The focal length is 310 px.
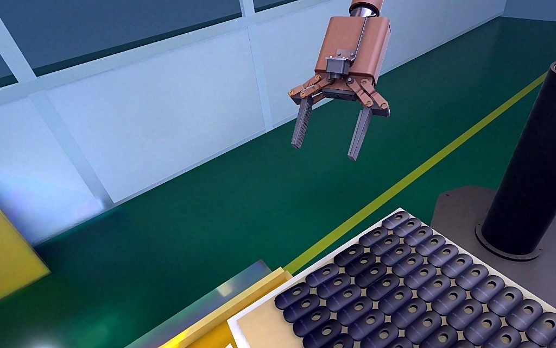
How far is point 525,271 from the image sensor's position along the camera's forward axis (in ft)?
3.164

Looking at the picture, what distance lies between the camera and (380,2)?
1.411ft

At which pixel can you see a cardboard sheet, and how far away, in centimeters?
(263, 325), 42.2 centimeters

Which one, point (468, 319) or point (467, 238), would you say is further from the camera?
point (467, 238)

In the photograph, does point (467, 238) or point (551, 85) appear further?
point (467, 238)

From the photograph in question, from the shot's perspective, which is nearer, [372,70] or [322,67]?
[372,70]

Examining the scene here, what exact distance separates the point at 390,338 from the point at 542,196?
0.752 meters

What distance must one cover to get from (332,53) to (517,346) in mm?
430

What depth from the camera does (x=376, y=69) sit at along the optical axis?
41.0 centimetres

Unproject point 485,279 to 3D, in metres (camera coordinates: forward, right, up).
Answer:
(0.441, 0.293, -0.149)

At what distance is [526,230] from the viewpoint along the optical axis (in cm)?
93.0

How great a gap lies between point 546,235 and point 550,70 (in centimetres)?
61.4

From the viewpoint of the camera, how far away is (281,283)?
0.591m

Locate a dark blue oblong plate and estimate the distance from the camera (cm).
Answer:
(387, 301), 42.8 cm

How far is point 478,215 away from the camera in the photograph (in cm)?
115.7

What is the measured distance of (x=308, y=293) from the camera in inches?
17.71

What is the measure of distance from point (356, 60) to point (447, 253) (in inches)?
12.83

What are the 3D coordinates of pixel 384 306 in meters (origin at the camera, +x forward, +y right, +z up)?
(0.422, 0.145, -0.180)

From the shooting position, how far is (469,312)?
412 mm
